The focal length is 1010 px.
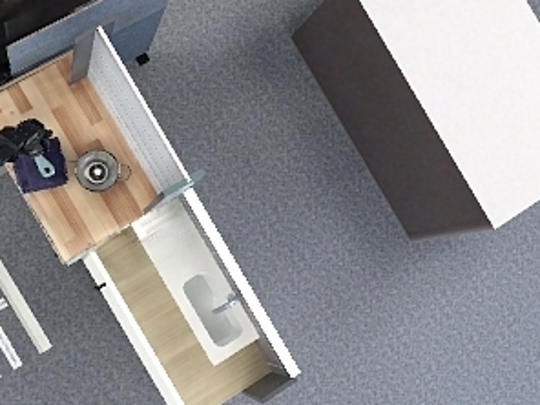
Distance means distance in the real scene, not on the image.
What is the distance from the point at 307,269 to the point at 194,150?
47.9 cm

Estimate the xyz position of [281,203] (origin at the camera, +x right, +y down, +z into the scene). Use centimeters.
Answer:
(3.5, 0.2, 297.0)

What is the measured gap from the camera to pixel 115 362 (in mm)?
2829

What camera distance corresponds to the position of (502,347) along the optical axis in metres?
3.073

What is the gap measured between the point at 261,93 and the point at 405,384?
37.68 inches

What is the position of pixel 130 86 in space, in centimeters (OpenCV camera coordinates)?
(-26.3, -21.9, 190.1)

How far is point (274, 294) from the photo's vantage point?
2.940 meters

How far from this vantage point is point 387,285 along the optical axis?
3.015 metres

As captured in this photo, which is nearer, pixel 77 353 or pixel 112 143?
pixel 112 143

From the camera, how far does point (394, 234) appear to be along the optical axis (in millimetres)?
3034

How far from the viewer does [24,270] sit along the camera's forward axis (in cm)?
280.0

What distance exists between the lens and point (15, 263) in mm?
2797

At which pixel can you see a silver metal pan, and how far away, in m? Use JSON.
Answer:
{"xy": [101, 157], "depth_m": 2.266}

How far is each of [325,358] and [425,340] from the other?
314 mm

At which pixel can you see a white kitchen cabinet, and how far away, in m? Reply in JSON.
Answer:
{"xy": [143, 343], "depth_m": 2.371}

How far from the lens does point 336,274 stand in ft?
9.792

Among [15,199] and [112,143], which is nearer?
[112,143]

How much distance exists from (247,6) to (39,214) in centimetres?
107.8
